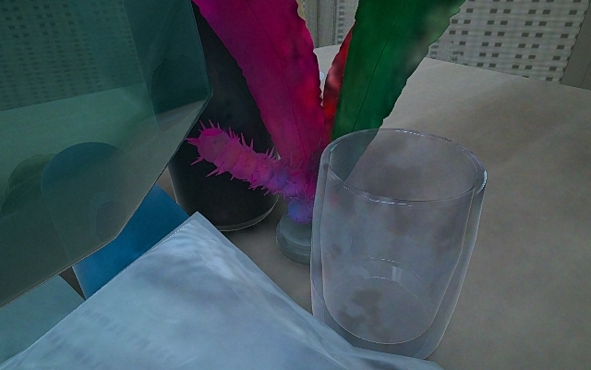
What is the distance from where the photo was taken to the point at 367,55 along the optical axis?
128 mm

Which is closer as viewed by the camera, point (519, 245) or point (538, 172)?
point (519, 245)

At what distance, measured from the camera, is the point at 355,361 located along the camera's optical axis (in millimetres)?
80

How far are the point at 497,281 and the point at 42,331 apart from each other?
0.561ft

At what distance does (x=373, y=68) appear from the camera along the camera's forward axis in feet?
0.41

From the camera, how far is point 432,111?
333 millimetres

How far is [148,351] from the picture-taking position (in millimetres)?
65

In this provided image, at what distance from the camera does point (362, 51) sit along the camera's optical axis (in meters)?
0.13

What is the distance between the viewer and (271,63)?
14.4 cm

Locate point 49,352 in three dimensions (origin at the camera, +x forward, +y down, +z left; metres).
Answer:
(0.064, 0.030, 0.044)

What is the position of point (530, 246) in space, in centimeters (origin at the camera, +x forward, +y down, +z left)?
(17.9, 3.0, -11.5)

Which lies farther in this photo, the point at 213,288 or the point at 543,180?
the point at 543,180

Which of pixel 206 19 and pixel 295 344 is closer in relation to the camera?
pixel 295 344

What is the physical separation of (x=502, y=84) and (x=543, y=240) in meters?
0.27

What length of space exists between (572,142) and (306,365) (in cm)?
29.9

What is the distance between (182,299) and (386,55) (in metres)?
0.10

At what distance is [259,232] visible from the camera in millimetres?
192
